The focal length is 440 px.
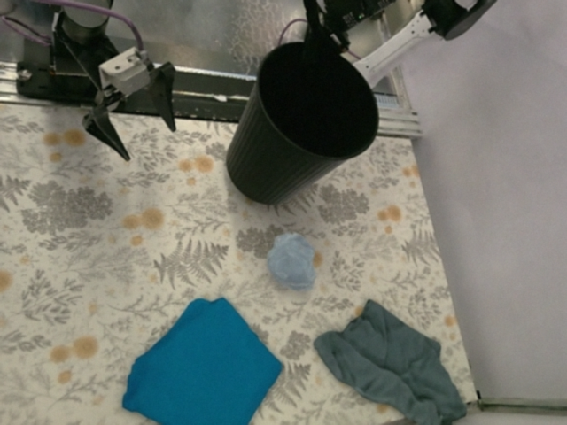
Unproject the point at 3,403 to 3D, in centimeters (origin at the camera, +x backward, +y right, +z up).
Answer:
(-69.2, -43.5, -29.7)

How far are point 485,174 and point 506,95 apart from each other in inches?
7.61

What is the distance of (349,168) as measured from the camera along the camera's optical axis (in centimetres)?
114.4

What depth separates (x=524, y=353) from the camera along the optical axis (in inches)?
40.04

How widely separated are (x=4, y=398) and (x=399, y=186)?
968 millimetres

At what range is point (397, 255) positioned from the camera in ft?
3.643

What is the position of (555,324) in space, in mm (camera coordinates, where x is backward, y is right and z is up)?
(-951, 581, -240)

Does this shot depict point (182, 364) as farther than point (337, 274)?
No

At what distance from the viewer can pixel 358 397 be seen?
0.937m

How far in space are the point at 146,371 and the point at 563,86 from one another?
1001mm

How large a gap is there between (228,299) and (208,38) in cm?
64.3

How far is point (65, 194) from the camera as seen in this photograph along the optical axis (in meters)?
0.836

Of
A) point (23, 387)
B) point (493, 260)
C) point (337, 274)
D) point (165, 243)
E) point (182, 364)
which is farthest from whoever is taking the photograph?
point (493, 260)

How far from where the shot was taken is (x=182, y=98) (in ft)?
3.323

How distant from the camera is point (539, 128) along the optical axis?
38.50 inches

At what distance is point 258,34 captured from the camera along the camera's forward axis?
1.170 metres

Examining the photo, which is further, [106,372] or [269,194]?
[269,194]
